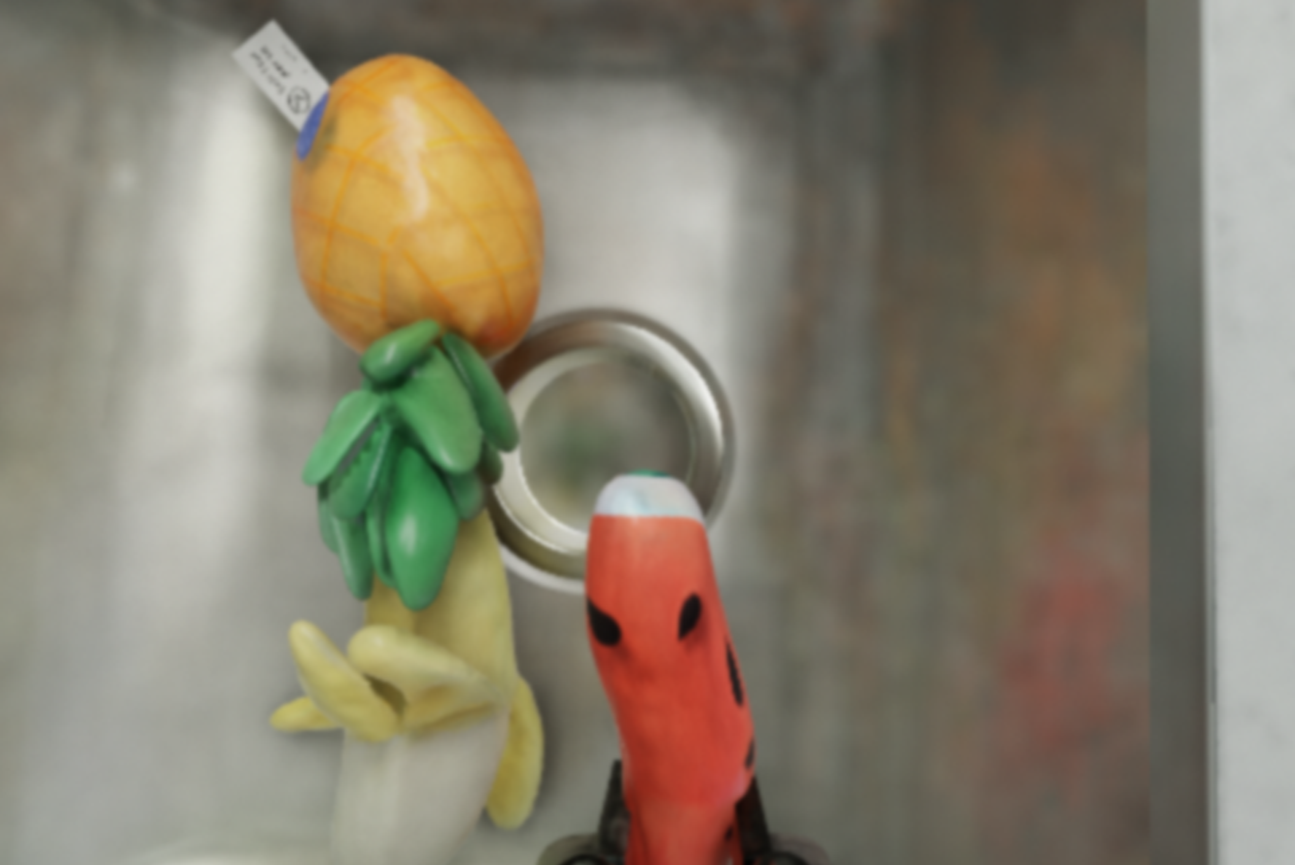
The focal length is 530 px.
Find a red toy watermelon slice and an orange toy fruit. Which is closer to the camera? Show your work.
Red toy watermelon slice: at (655, 634), depth ≈ 11.8 cm
Orange toy fruit: at (437, 273), depth ≈ 15.3 cm
Comparison: 11.8 < 15.3
Closer to the camera: red toy watermelon slice
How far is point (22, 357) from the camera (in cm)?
17.1
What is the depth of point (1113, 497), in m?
0.091
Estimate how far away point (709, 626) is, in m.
0.128
